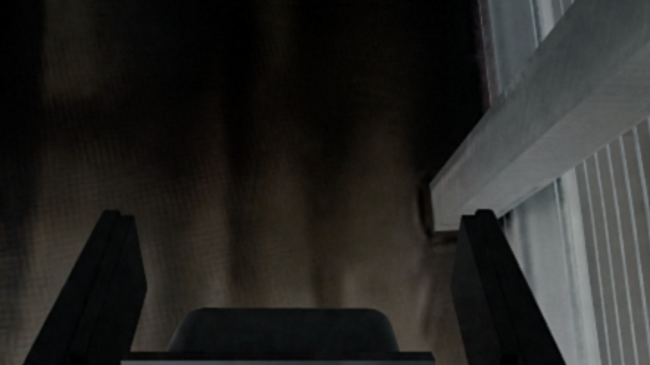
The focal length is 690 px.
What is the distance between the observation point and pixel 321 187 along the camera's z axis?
745 mm

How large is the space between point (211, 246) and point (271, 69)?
0.680 feet

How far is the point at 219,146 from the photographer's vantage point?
75.2 cm

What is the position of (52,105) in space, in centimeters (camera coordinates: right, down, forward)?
(-29.9, -8.4, 75.6)

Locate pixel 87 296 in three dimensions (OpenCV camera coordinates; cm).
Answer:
(-4.5, 2.2, 13.0)

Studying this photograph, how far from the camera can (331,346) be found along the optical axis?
0.07m

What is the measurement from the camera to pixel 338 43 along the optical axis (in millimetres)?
786

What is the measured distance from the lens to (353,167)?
75.2cm

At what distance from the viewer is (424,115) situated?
76.9cm

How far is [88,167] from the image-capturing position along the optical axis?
741 millimetres

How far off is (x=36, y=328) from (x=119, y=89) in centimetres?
26.9

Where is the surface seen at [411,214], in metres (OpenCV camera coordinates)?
(0.091, 0.034, 0.742)

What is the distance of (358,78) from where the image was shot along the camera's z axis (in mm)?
777

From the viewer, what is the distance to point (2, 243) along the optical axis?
71.8 cm
